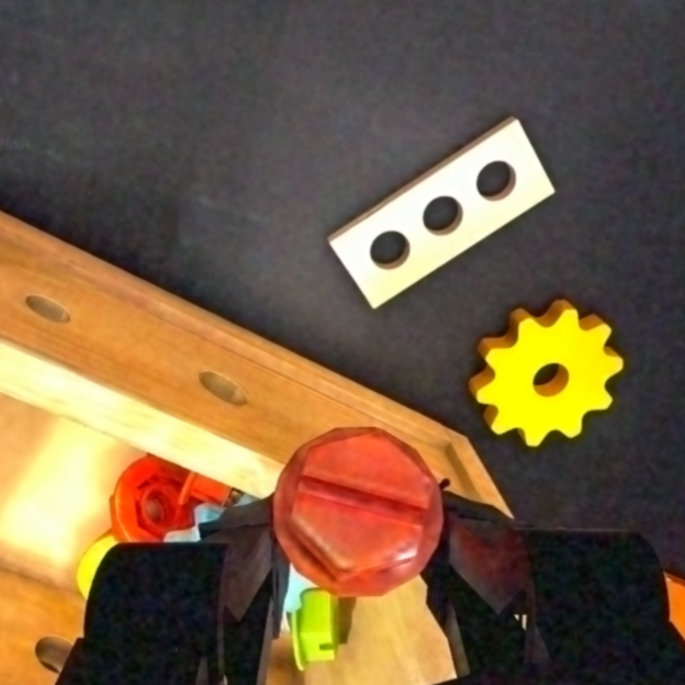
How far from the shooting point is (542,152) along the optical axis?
0.949ft

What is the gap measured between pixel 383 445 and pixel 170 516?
0.140 meters

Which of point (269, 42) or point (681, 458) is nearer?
point (269, 42)

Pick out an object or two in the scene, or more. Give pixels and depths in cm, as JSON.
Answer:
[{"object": "short strip", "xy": [400, 277], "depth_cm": 29.2}, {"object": "yellow gear", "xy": [525, 356], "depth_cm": 31.0}, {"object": "red plastic screw", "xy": [390, 508], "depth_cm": 17.2}]

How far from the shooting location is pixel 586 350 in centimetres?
31.4

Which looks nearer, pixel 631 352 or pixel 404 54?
pixel 404 54

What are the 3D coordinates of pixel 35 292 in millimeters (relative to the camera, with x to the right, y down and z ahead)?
(-83, -14, 240)

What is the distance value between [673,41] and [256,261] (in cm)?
14.9

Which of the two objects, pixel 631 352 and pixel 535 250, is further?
pixel 631 352

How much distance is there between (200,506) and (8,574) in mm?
84

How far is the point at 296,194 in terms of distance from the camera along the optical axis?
0.280 metres

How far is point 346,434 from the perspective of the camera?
0.183 m

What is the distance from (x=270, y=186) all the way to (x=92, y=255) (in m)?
0.059

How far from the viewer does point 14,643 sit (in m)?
0.278

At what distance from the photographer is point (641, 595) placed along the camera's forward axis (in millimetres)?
128

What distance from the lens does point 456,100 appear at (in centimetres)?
27.6

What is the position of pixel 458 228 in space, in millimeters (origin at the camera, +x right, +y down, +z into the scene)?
(37, -37, 289)

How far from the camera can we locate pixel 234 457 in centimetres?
23.2
